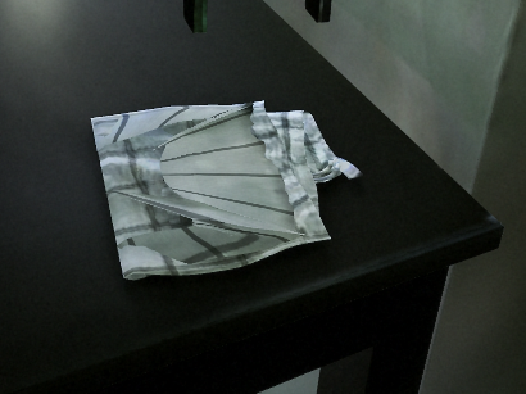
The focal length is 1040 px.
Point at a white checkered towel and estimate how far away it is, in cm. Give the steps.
Pixel: (198, 213)
Edge pixels: (109, 201), (352, 165)
Apparent span = sqrt((352 - 109)^2 + (201 - 165)^2) = 246 px
Actual span ≈ 14.8 cm
Depth = focal length * actual span / apparent span = 1040 * 14.8 / 246 = 62.6 cm
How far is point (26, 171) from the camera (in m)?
0.60
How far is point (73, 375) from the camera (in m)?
0.49
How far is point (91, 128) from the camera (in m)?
0.64
